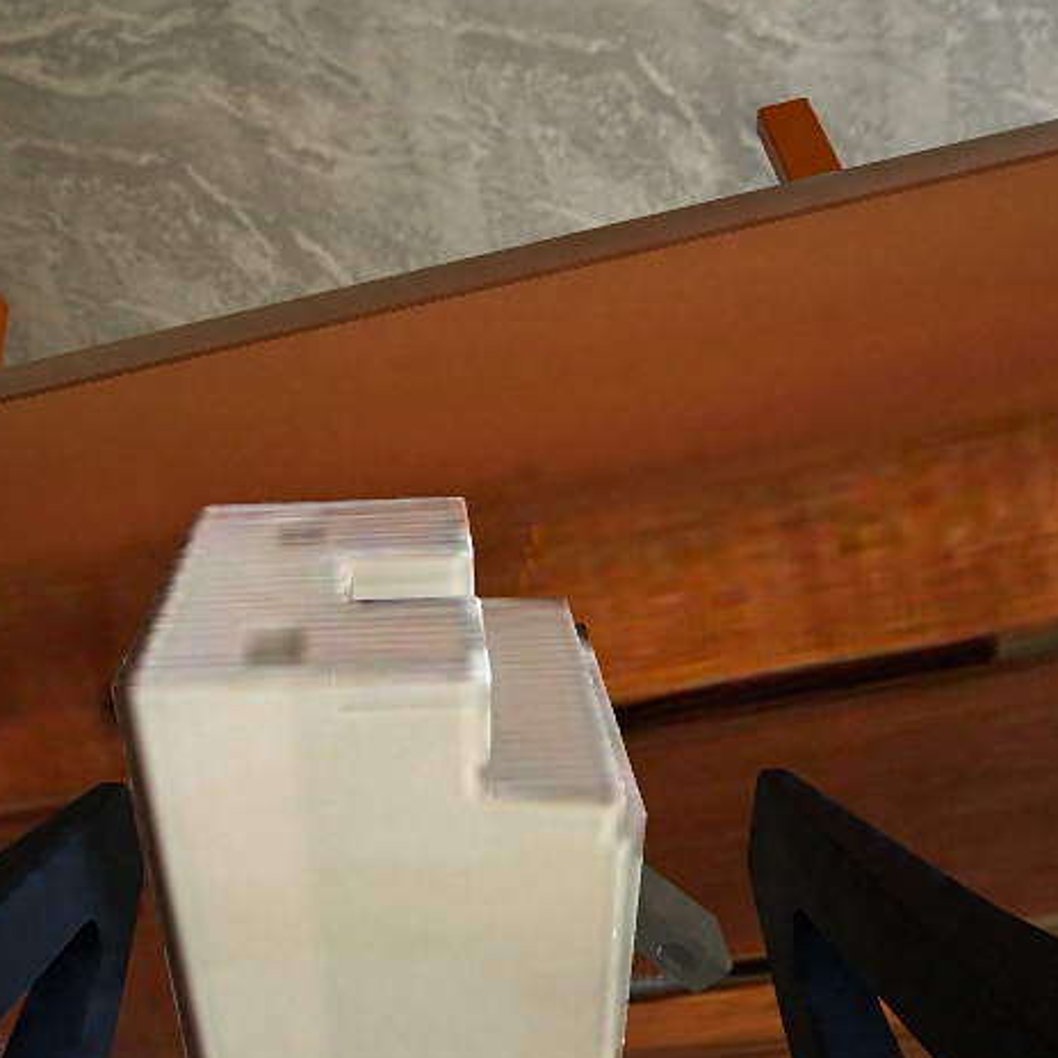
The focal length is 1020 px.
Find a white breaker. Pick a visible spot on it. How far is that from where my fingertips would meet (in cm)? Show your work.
Where the fingertips would meet: at (440, 818), depth ≈ 11.6 cm
White breaker: at (304, 792), depth ≈ 9.4 cm
Forward = object depth - fingertip depth = 9.4 - 11.6 = -2.2 cm
Right of the fingertips ≈ -1.3 cm
Down from the fingertips ≈ -0.9 cm
Distance = √(forward² + right² + down²) = √((-2.2)² + (-1.3)² + (-0.9)²) = 2.7 cm
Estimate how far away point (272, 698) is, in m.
0.089
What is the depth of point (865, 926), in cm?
8.5
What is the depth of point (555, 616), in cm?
11.9
